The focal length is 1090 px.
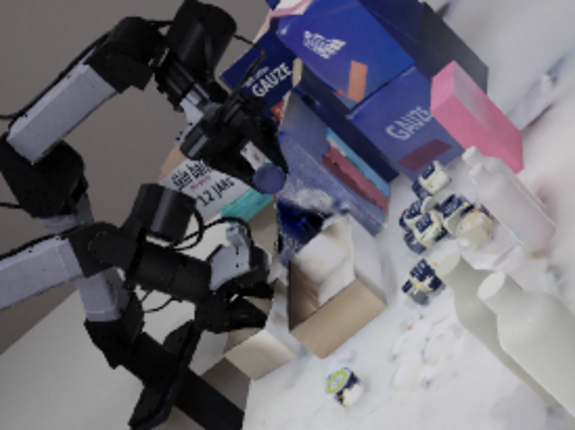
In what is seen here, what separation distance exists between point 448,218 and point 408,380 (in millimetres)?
229

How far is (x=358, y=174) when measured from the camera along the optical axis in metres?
1.52

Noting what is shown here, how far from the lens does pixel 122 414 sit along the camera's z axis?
6.485 ft

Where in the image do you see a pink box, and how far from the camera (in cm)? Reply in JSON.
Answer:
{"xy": [494, 132], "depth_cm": 130.1}

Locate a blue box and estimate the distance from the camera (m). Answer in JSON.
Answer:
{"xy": [383, 186], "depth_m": 1.558}

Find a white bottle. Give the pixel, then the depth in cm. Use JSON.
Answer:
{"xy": [555, 366], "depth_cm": 83.5}

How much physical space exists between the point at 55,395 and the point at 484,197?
4.805ft

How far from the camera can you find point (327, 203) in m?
1.48

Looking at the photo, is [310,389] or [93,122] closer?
[310,389]

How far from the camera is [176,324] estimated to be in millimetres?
2090

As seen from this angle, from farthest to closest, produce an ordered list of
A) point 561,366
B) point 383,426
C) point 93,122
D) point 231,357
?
point 93,122 → point 231,357 → point 383,426 → point 561,366

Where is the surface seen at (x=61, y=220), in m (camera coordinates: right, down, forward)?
(-0.307, 0.007, 1.512)

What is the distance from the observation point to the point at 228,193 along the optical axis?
5.446 feet

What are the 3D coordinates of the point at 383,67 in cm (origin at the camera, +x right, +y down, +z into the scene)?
(12.4, -19.0, 141.2)

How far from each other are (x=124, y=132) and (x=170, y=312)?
4.019 feet

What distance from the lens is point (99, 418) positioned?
2.05 metres

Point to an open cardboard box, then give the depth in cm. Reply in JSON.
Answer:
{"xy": [331, 274], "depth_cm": 151.4}

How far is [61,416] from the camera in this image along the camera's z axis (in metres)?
2.23

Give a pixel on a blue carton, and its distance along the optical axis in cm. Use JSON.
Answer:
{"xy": [346, 42], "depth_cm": 139.9}

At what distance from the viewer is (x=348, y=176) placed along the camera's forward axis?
149.5 centimetres

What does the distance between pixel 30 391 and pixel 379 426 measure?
154.0 cm

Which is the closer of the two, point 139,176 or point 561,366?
point 561,366
